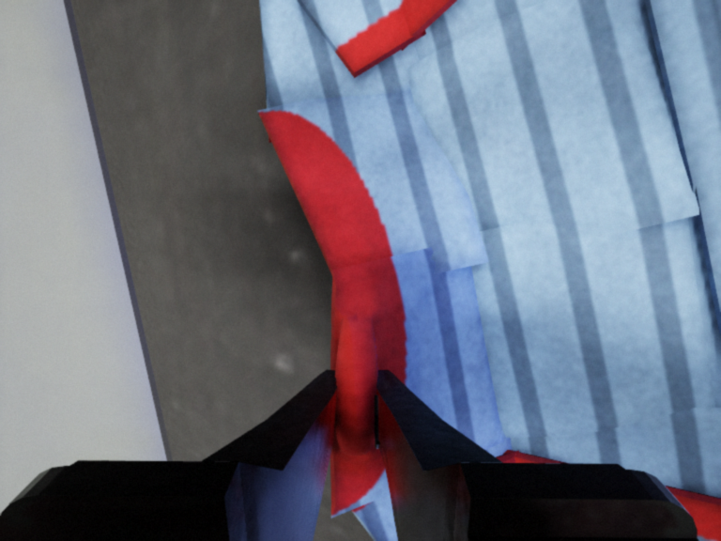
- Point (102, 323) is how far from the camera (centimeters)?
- 37.3 cm.
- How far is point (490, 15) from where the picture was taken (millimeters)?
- 159 mm.
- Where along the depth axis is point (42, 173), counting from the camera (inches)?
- 13.1 in.
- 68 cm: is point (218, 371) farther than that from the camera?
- No.
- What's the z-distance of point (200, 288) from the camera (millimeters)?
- 325 mm.
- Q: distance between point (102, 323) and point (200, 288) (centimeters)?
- 12.2 cm.
